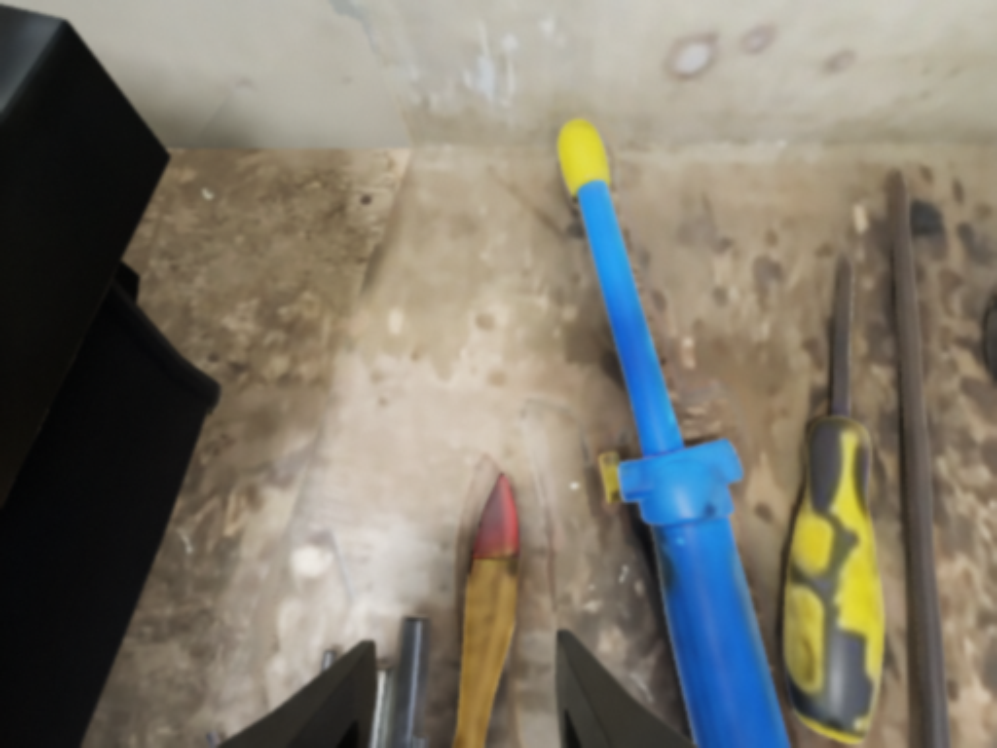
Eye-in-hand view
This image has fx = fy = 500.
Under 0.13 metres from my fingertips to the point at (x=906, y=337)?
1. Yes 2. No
2
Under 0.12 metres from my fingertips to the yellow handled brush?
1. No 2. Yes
2
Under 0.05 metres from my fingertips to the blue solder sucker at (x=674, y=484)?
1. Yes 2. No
2
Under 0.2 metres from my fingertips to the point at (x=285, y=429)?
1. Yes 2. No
1
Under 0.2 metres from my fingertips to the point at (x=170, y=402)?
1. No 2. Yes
2
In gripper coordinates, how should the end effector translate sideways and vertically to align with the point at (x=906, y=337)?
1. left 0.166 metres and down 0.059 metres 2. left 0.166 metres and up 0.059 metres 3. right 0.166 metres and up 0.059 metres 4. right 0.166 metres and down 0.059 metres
3
